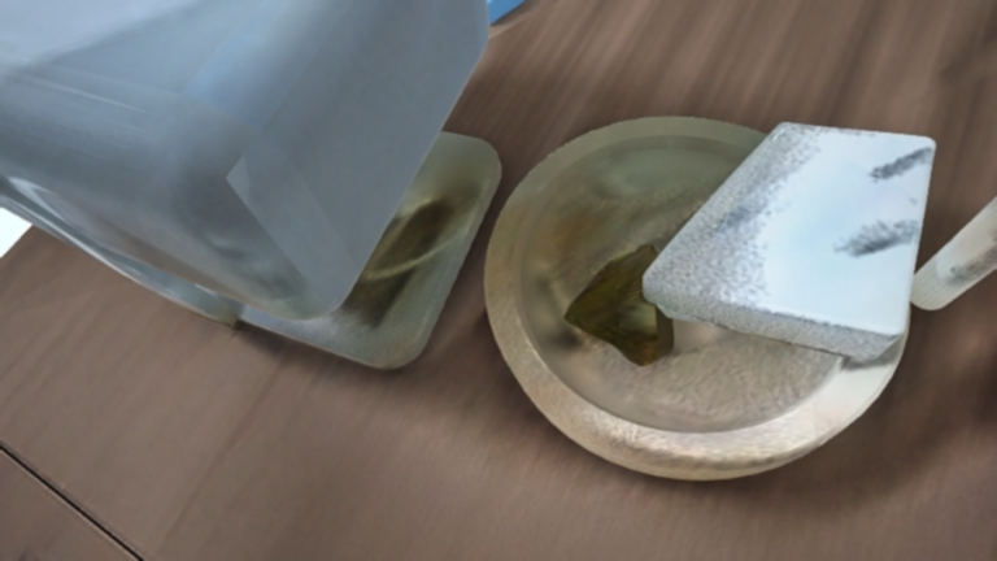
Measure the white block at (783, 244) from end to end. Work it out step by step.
Actual span ≈ 9.1 cm
Opposite edges: (767, 338), (804, 124)
Span in the image = √((804 − 767)² + (338 − 124)²) = 217 px
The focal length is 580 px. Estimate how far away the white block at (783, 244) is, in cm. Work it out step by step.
Distance = focal length × actual span ÷ span in the image = 580 × 9.1 ÷ 217 = 24.3 cm
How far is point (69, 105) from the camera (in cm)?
15.6
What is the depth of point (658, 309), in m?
0.24
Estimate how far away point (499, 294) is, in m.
0.27
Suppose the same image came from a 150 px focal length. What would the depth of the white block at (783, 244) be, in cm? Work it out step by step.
Distance = focal length × actual span ÷ span in the image = 150 × 9.1 ÷ 217 = 6.3 cm
